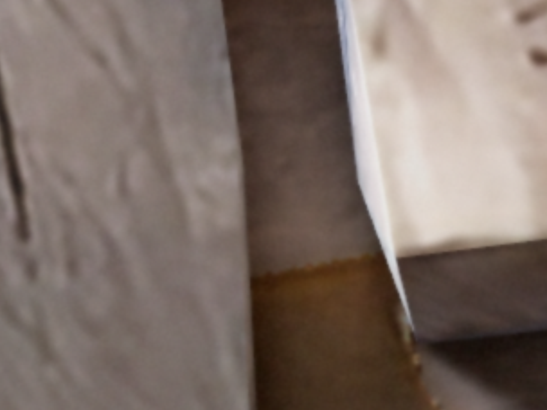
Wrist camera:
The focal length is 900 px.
what depth is point <506, 186> at
Round it. Spell it out. Answer: sixteen centimetres
What's the depth to the grey-brown wood strip at pixel <72, 218>? Round it. Spell it out. Answer: seventeen centimetres
Estimate depth: point <439, 225>. Round it. Spell it out. Answer: sixteen centimetres
